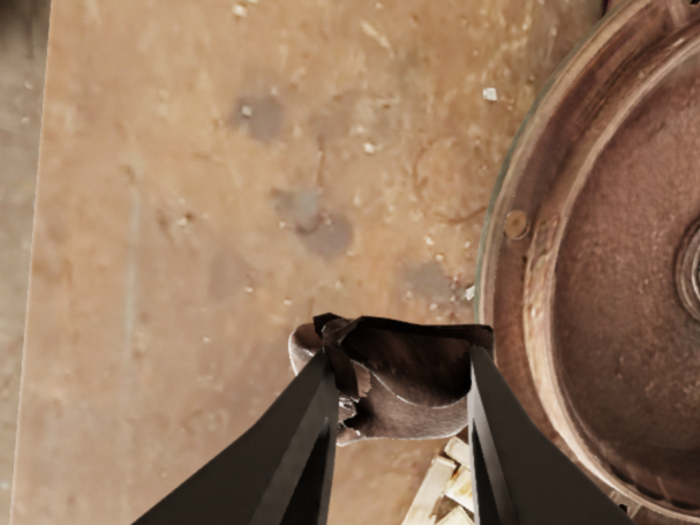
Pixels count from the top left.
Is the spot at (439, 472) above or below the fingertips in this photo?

below

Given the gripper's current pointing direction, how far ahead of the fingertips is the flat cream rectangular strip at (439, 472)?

about 0.041 m

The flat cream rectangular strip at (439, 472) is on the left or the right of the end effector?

right

